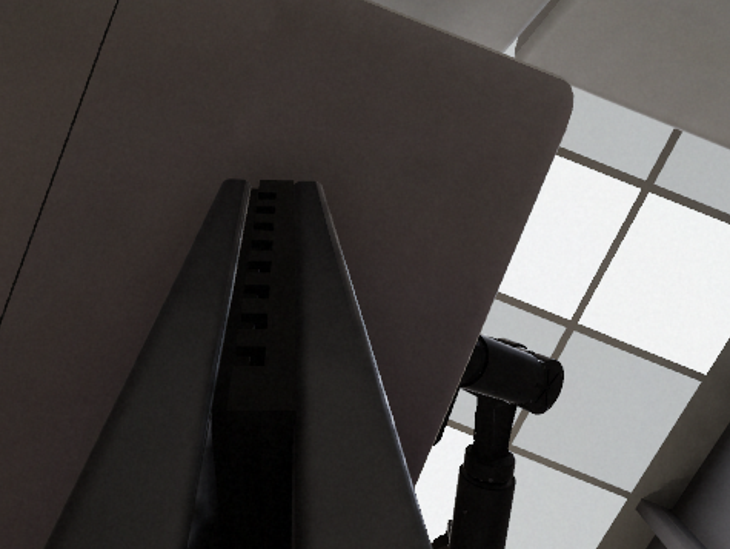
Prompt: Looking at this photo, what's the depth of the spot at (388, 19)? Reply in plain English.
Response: I'd say 9.0 cm.

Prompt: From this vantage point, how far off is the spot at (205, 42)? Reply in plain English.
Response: 8.6 cm or so.

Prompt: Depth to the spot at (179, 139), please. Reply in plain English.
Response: I'd say 8.5 cm.

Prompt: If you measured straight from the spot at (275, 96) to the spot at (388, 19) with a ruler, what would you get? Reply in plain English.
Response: That's roughly 2.2 cm.

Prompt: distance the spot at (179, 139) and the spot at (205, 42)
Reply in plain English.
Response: 1.6 cm

